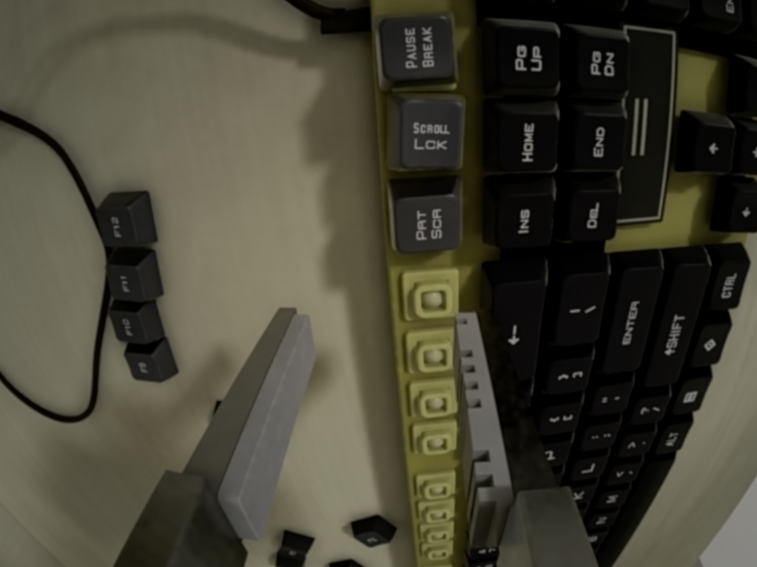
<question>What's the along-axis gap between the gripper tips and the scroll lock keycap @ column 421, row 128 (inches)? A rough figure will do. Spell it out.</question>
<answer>One inch.</answer>
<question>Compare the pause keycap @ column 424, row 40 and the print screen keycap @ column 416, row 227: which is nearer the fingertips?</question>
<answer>The print screen keycap.</answer>
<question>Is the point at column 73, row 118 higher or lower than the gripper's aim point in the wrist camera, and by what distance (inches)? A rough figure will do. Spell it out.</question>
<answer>Two inches up.</answer>
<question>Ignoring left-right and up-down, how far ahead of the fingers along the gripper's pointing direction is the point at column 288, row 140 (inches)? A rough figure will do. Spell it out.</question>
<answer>Two inches.</answer>
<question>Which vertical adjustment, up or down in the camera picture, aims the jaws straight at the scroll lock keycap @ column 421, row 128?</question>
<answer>Up.</answer>
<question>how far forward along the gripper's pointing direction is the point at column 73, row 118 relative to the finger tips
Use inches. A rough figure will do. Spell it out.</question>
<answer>Two inches.</answer>
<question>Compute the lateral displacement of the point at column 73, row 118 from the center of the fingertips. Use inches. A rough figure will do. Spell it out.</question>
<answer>Four inches left.</answer>
